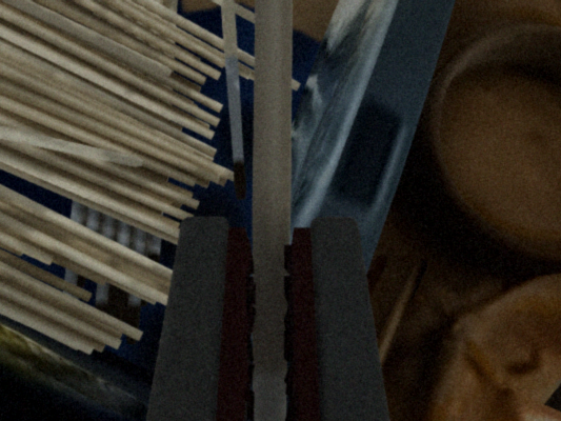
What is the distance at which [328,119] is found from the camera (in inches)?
5.93

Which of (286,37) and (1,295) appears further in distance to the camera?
(1,295)

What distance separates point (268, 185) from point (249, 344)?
0.02 metres

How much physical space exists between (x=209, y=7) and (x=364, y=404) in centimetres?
25.2

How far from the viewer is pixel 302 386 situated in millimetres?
72

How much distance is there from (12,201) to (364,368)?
0.19m

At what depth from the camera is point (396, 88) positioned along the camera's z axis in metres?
0.17

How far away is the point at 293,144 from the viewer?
0.936 feet

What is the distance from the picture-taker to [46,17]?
25.4 centimetres

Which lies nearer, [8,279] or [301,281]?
[301,281]

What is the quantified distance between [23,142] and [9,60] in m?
0.04

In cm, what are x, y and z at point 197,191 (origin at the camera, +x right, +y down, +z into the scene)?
(-3.0, -0.7, 27.7)

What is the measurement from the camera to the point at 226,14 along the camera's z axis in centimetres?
26.6

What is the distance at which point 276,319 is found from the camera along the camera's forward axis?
95mm

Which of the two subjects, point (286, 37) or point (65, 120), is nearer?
point (286, 37)

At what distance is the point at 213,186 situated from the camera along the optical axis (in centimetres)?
27.9

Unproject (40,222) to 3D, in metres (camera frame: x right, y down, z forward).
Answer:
(-0.076, 0.004, 0.243)
